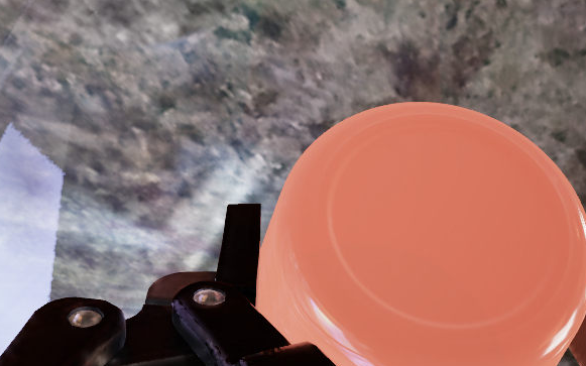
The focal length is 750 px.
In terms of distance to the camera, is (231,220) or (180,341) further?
(231,220)

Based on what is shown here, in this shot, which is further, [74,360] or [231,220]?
[231,220]

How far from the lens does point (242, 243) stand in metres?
0.141

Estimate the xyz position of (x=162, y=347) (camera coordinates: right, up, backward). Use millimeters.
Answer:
(-20, -25, -114)

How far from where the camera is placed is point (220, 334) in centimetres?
10.7

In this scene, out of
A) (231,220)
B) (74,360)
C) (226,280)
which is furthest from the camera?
(231,220)

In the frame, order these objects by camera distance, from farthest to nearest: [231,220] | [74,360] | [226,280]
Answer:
[231,220] → [226,280] → [74,360]

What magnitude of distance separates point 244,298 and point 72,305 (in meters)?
0.026

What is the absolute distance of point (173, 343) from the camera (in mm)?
115

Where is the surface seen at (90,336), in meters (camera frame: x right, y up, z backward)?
(-0.029, -0.022, -0.106)

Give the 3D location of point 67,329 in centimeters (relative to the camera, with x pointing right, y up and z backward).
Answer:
(-3.2, -2.1, -10.7)

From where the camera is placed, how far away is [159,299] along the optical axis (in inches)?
4.92

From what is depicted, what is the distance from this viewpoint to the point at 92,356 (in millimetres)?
103

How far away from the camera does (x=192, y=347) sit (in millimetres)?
110

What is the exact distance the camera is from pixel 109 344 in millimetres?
107

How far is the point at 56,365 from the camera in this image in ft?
0.325

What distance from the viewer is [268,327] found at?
0.109 meters
